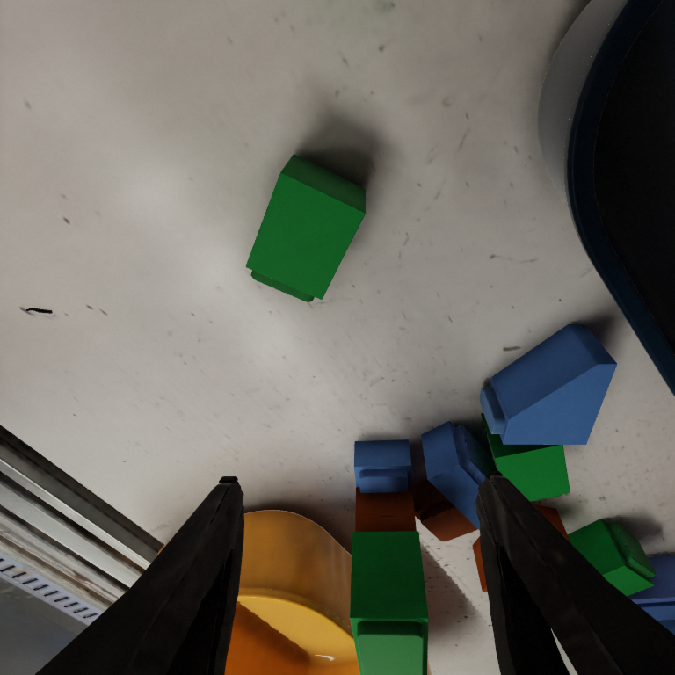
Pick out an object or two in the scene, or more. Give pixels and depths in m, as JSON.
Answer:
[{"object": "blue toy brick", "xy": [535, 386], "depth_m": 0.197}, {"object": "green toy brick", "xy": [380, 597], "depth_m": 0.181}, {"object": "brown toy brick", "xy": [381, 507], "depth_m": 0.235}]

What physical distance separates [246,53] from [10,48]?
0.09m

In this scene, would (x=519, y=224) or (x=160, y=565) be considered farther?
(x=519, y=224)

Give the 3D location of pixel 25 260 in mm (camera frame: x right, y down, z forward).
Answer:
(-145, -36, 202)

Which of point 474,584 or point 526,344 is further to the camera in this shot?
point 474,584

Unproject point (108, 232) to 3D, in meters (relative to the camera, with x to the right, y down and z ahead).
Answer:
(-0.102, -0.047, 0.192)

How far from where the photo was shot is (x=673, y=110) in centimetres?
15.2

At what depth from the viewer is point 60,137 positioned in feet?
0.56

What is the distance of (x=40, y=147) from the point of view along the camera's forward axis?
6.83 inches

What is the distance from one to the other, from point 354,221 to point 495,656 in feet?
1.45

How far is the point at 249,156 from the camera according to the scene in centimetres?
17.1

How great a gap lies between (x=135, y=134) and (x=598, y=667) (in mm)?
201

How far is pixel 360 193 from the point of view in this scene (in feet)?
0.55

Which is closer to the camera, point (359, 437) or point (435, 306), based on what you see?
point (435, 306)

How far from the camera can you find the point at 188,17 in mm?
148

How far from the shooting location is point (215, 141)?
169 millimetres

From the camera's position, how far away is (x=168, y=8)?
14.7 centimetres

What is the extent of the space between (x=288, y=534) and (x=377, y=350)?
0.450 ft
